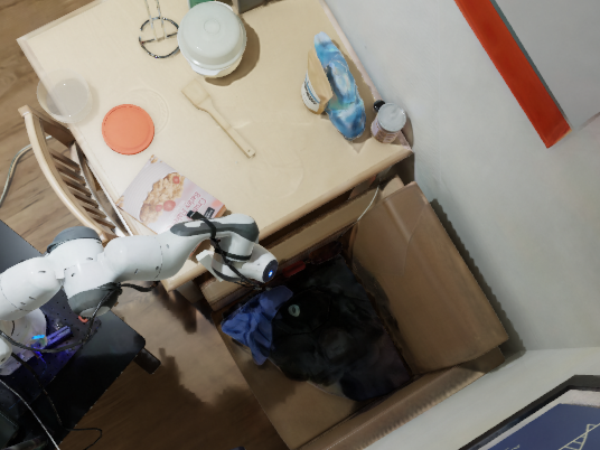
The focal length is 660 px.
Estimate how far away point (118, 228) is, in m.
2.217
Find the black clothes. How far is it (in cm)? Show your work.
Position in the image: (373, 358)
Opposite edges: (276, 366), (376, 312)
Apparent span = sqrt((376 - 276)^2 + (366 - 312)^2) = 114 px
Actual span ≈ 40.1 cm
Depth = focal length * actual span / apparent span = 660 * 40.1 / 114 = 232.2 cm
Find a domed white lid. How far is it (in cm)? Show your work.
Position in the image: (218, 31)
Opposite edges: (212, 2), (212, 70)
Apparent span = 70 - 2 = 68 px
Actual span ≈ 19.3 cm
Depth = focal length * actual span / apparent span = 660 * 19.3 / 68 = 187.3 cm
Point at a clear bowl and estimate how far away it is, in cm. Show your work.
Position in the image: (57, 87)
Opposite edges: (47, 112), (83, 77)
Apparent span = sqrt((83 - 47)^2 + (112 - 77)^2) = 50 px
Actual span ≈ 15.3 cm
Depth = focal length * actual span / apparent span = 660 * 15.3 / 50 = 202.0 cm
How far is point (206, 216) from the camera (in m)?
1.973
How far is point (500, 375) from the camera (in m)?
2.065
